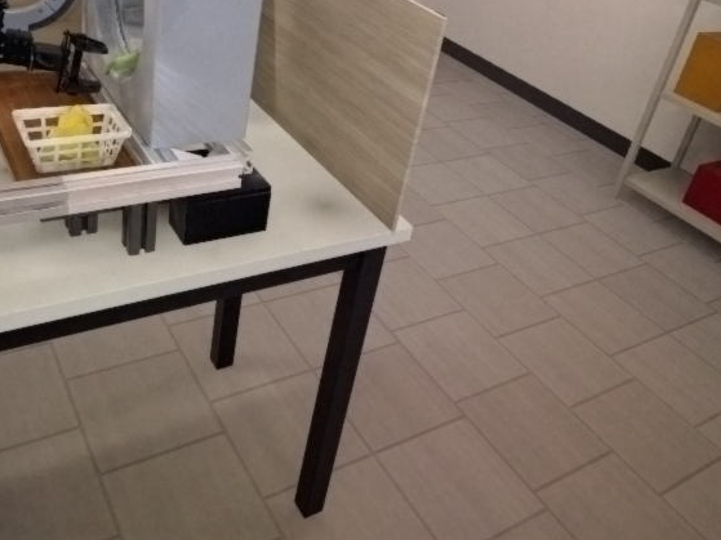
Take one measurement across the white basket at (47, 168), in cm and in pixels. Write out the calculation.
Actual size ≈ 14.5 cm
Edge pixels: (23, 142), (131, 133)
Apparent size = √((131 - 23)² + (142 - 133)²) = 108 px
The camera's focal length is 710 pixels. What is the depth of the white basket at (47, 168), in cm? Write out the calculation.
Depth = focal length · actual size / apparent size = 710 · 14.5 / 108 = 95.3 cm
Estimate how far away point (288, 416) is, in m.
1.819
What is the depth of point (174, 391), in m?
1.831
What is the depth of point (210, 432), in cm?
173.7
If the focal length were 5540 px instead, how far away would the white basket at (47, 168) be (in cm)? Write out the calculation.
Depth = focal length · actual size / apparent size = 5540 · 14.5 / 108 = 743.8 cm
